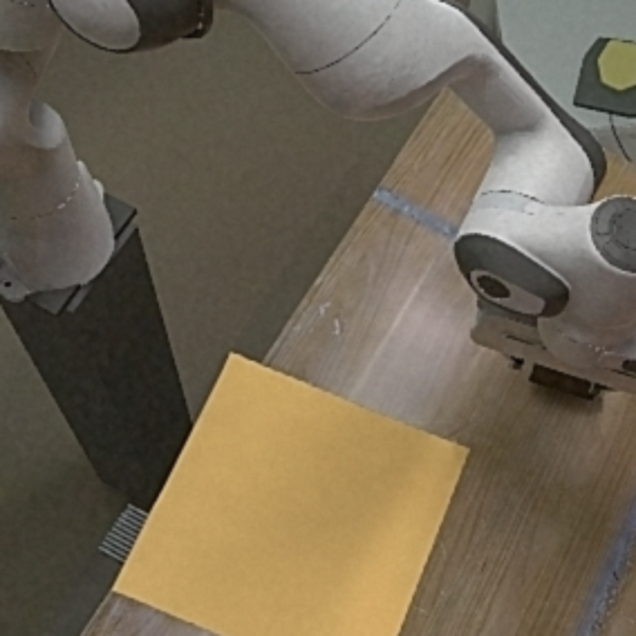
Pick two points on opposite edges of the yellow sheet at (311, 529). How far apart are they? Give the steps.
Physical size ≈ 30.2 cm
Opposite edges: (170, 472), (420, 574)
Apparent size = √((420 − 170)² + (574 − 472)²) = 270 px
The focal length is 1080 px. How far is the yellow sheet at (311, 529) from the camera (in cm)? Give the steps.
Distance = focal length × physical size / apparent size = 1080 × 30.2 / 270 = 120.8 cm
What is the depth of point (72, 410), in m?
1.716
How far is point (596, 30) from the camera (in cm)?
222.6
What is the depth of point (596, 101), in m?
2.130
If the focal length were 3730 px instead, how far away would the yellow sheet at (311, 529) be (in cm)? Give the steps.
Distance = focal length × physical size / apparent size = 3730 × 30.2 / 270 = 417.2 cm
